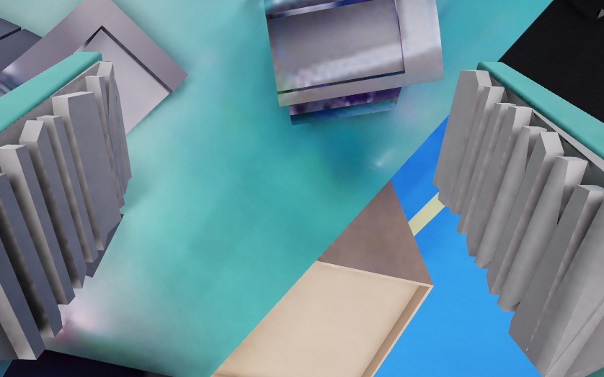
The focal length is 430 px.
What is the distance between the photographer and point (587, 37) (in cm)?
49.0

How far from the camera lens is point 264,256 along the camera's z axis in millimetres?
215

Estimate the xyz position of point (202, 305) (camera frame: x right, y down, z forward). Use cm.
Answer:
(-5.4, 6.4, 23.2)

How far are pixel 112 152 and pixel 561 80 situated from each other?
0.570 meters

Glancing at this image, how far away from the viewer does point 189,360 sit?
25.9 centimetres

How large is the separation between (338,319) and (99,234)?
0.765 metres

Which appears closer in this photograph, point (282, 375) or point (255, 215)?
point (255, 215)

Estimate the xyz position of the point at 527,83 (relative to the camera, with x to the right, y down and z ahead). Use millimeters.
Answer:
(33, -16, 66)

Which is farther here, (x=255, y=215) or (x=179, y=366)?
(x=179, y=366)

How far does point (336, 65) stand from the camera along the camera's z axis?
0.107m

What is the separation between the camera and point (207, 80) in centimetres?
16.4

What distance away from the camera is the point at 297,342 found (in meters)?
0.820

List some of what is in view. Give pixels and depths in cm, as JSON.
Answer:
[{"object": "housing", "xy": [383, 35], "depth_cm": 10.6}]

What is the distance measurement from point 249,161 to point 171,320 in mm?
113

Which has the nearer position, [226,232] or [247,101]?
[247,101]

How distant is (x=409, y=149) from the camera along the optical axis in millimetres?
185

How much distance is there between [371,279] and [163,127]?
614 mm

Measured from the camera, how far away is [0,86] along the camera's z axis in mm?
118
